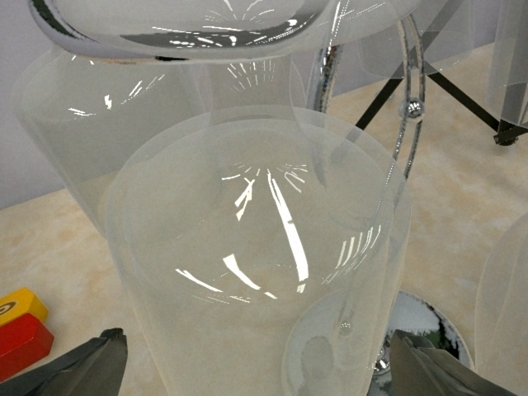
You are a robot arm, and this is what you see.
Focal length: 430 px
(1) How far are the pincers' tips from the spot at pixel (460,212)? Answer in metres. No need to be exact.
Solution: 0.40 m
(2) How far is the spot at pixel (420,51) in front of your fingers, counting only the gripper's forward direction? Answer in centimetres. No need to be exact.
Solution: 13 cm
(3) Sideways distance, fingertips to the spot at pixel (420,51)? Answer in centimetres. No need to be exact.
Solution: 7 cm to the right
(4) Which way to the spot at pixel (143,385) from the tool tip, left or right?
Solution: left
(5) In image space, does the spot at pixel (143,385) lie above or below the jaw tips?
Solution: below
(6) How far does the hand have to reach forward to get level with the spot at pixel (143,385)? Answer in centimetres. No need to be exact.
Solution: 10 cm
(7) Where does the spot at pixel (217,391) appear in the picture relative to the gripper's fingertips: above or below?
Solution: below
